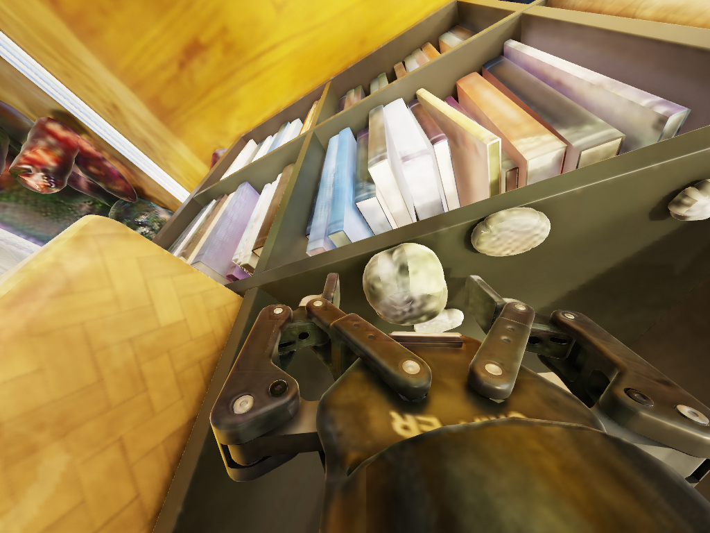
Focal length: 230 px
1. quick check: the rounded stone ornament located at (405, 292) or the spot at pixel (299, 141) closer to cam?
rounded stone ornament located at (405, 292)
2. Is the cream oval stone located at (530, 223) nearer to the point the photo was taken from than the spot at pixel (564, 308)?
Yes.
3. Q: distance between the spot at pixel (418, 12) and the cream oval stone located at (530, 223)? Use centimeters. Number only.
75.6
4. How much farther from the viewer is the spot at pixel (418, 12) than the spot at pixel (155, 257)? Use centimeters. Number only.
40.8
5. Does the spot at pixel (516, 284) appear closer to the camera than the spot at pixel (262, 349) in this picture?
No.
